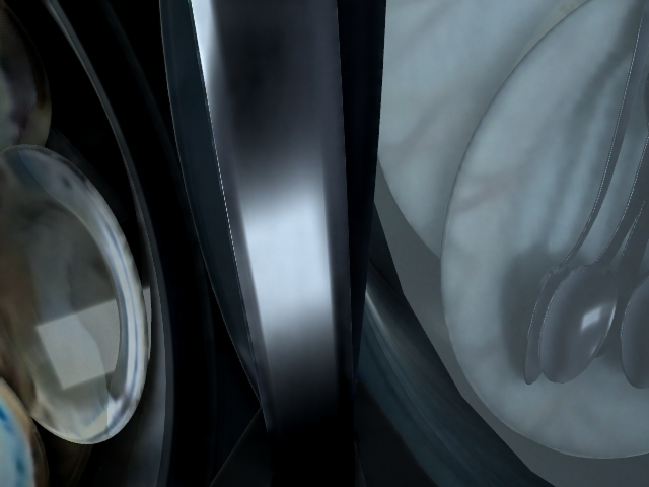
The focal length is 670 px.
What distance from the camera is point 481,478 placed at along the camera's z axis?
9.56 inches

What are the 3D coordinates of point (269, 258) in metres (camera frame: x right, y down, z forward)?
(-0.006, 0.002, 0.078)

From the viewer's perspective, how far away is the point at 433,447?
0.724 ft

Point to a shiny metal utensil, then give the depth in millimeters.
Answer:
[303,362], 83 millimeters

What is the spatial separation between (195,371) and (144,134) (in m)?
0.077

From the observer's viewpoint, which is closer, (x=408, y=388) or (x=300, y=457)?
(x=300, y=457)

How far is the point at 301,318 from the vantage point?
8.1 centimetres

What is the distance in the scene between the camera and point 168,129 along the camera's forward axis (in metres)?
0.190

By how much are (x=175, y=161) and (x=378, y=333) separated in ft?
0.297

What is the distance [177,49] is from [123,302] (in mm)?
135

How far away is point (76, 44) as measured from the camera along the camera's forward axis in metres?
0.198

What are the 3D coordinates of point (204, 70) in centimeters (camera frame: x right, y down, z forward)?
(-1.3, -1.8, 7.2)

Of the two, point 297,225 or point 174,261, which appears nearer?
point 297,225

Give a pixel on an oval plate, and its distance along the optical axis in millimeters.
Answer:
(134,375), 271 millimeters

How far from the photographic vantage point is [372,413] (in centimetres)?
9.6

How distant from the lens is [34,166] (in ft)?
0.846

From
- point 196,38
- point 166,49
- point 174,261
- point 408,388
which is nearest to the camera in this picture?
point 196,38

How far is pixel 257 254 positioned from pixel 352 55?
0.084 feet

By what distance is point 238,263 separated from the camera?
0.078 metres
